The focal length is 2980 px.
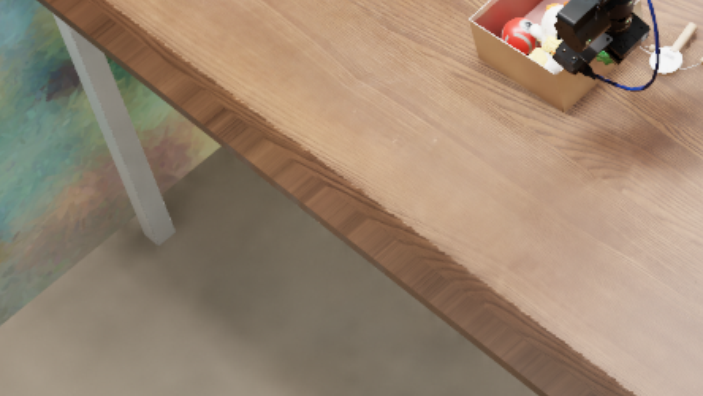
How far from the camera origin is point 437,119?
459.9 cm

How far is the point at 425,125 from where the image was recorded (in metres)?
4.596

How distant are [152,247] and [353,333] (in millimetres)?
456

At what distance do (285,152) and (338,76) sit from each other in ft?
0.537

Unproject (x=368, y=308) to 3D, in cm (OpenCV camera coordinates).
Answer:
(3.0, 19.8, 536.2)

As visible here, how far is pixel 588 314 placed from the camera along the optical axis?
4315mm

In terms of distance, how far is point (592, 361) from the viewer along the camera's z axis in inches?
167.81

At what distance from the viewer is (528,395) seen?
16.982 feet

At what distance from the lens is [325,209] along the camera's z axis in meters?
4.533

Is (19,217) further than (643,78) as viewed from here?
Yes

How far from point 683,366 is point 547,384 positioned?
0.640 feet

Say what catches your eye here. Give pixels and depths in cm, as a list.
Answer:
- white rattle drum [672,60]: 456.3 cm

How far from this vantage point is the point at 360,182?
179.19 inches

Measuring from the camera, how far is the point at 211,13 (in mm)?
4832

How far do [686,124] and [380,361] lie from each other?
99.3 centimetres

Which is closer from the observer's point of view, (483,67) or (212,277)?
(483,67)

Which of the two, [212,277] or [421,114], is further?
[212,277]

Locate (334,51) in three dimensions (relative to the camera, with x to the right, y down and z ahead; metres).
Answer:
(-0.026, -0.232, 4.728)
